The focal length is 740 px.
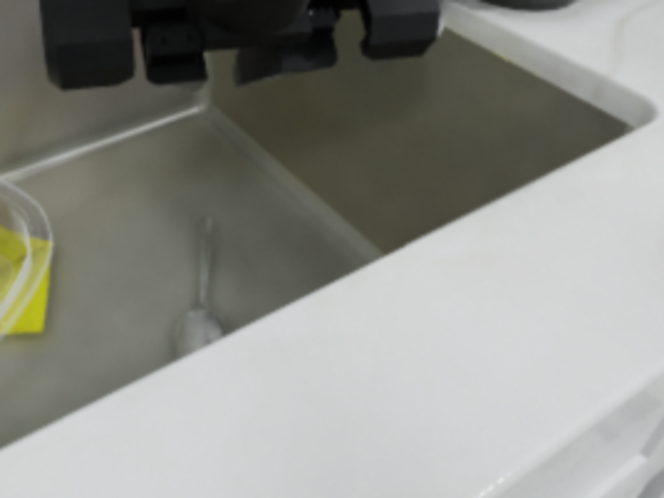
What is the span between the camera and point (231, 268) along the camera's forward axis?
592 millimetres

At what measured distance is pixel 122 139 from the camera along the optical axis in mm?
683

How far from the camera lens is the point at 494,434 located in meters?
0.243

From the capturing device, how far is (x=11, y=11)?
1.763 feet

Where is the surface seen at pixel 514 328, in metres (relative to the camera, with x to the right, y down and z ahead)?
(0.057, 0.025, 0.274)

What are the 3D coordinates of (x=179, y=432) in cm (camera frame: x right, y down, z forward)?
(-4.7, 5.4, 22.5)

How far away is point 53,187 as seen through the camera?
0.630 meters

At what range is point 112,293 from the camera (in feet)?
1.842

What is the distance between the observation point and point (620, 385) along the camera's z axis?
0.263m

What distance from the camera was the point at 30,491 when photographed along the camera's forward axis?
0.204 meters

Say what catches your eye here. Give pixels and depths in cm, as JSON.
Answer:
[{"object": "spoon", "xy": [206, 325], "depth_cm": 53.8}]
